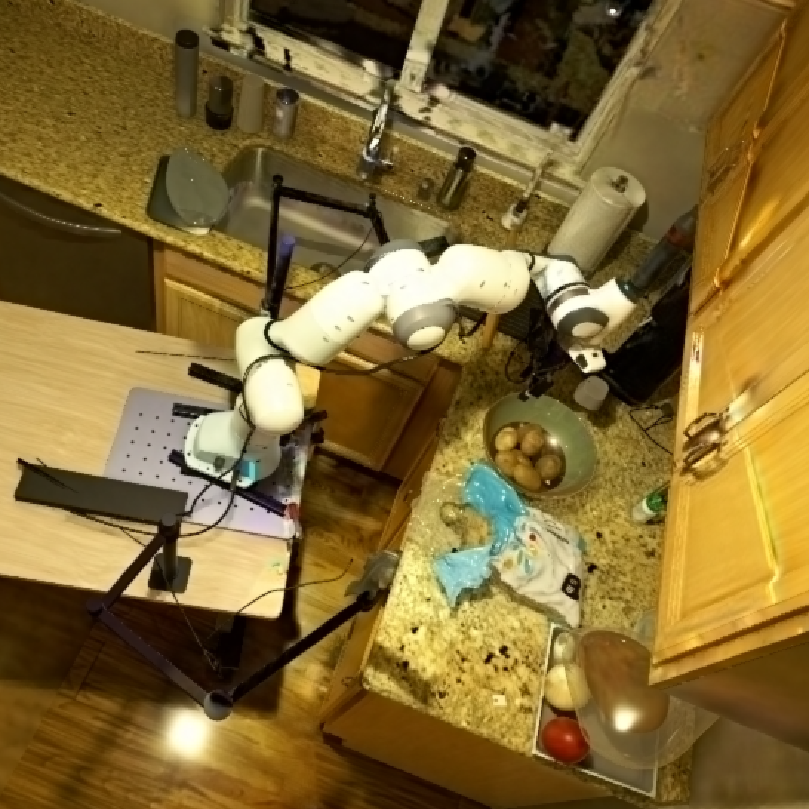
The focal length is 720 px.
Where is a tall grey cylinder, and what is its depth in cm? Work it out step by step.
Pixel: (190, 68)
Endpoints: (186, 29), (186, 117)
Size in pixels = 117 - 29 = 88 px
Physical size ≈ 24.7 cm
Distance = focal length × physical size / size in pixels = 720 × 24.7 / 88 = 202.1 cm
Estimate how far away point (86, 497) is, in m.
1.591
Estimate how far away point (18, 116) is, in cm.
207.1
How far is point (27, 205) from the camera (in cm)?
208.6
